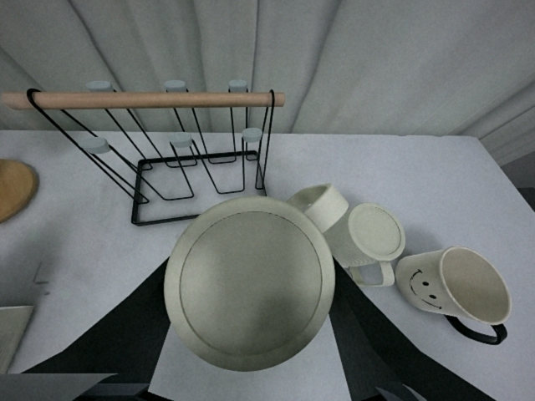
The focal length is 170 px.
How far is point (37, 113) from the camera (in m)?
0.321
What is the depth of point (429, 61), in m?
0.307
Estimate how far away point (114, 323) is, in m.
0.070
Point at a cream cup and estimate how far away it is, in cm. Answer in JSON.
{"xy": [467, 276], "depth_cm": 27.2}
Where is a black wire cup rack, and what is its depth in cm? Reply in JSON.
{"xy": [33, 98], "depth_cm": 15.7}
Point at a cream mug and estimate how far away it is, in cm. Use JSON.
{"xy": [262, 282], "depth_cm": 8.2}
